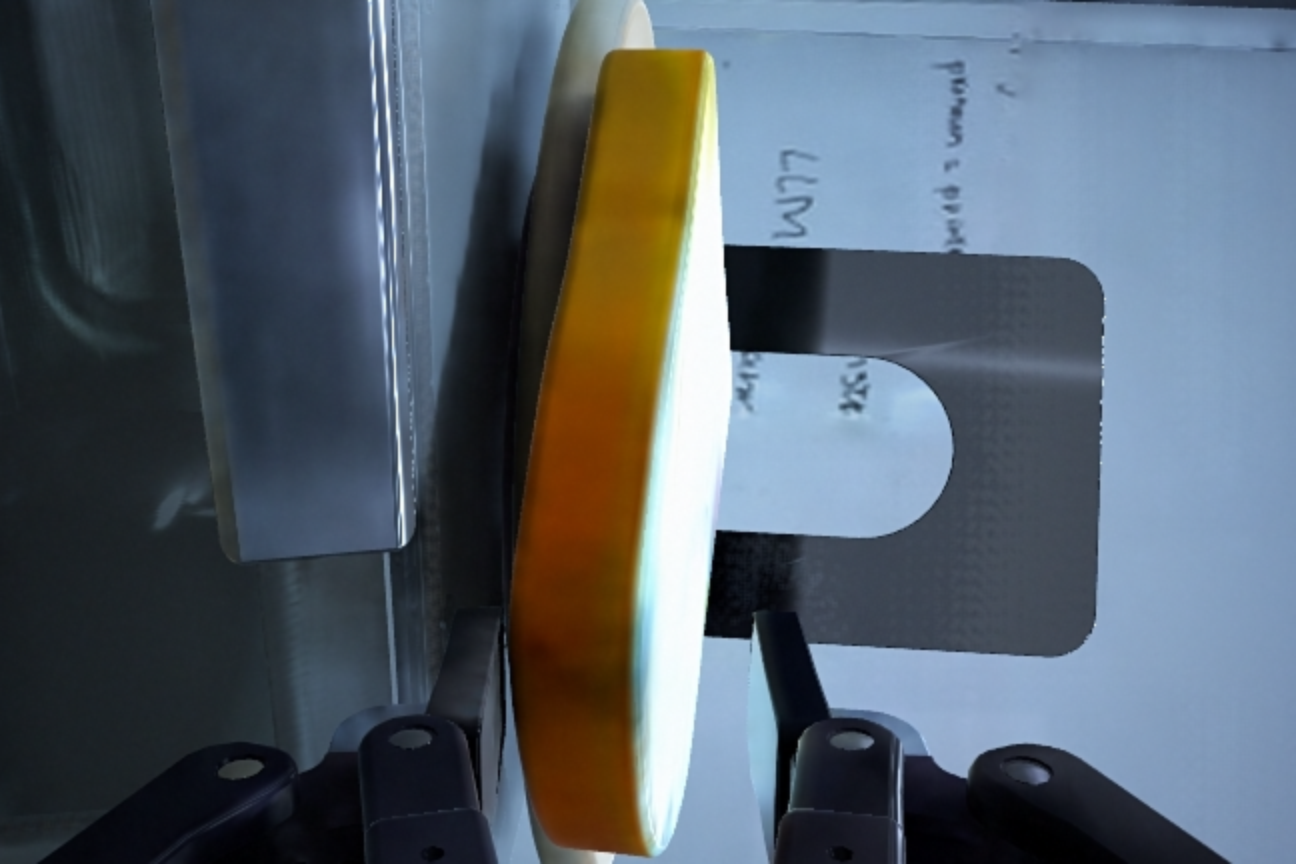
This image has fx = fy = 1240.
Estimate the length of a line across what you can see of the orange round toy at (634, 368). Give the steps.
Physical size ≈ 13.8 cm
Opposite edges: (580, 849), (671, 50)
Size in the image = √((671 - 580)² + (849 - 50)²) = 804 px
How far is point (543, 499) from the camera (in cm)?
18.4
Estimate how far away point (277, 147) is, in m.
0.115
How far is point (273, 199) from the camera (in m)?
0.117
